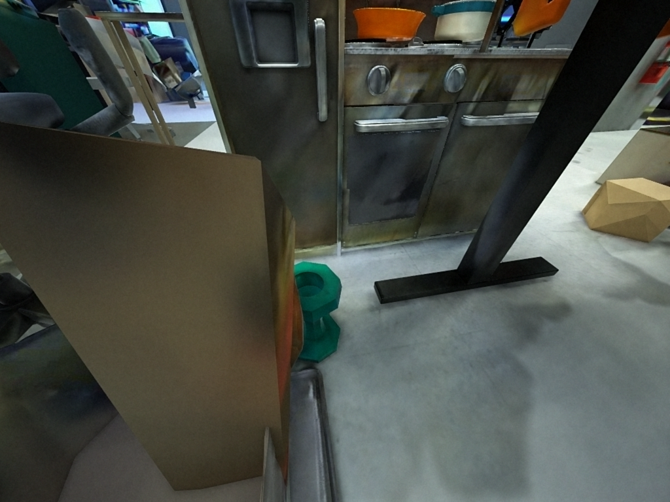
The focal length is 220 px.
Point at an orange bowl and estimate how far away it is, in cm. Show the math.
Pixel: (371, 21)
Edge pixels: (358, 24), (419, 24)
Span in the image = 419 - 358 = 61 px
Real span ≈ 13.4 cm
Distance = focal length · real span / span in the image = 220 · 13.4 / 61 = 48.3 cm
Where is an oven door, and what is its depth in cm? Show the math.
Pixel: (380, 184)
Edge pixels: (397, 239), (400, 105)
Span in the image = √((400 - 397)² + (239 - 105)²) = 134 px
Real span ≈ 42.6 cm
Distance = focal length · real span / span in the image = 220 · 42.6 / 134 = 69.9 cm
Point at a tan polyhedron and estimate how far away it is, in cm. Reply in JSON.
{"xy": [642, 207], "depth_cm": 79.4}
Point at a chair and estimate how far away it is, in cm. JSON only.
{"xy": [113, 80], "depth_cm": 39.8}
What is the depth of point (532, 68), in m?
0.535
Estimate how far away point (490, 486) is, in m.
0.365
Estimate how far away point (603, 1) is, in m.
0.310
